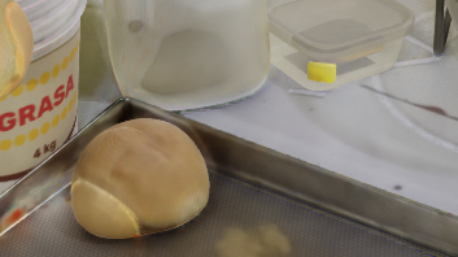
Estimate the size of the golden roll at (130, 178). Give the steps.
Actual span ≈ 10.8 cm
Edges: (71, 190), (204, 164)
Apparent span = √((204 - 71)² + (190 - 164)²) = 136 px
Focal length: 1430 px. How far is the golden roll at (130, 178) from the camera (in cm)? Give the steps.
Depth = focal length · actual span / apparent span = 1430 · 10.8 / 136 = 113.6 cm
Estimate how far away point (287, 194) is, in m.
1.14
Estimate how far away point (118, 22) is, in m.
1.26
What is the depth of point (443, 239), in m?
1.07
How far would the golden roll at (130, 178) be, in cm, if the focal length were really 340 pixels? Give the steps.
Depth = focal length · actual span / apparent span = 340 · 10.8 / 136 = 27.0 cm
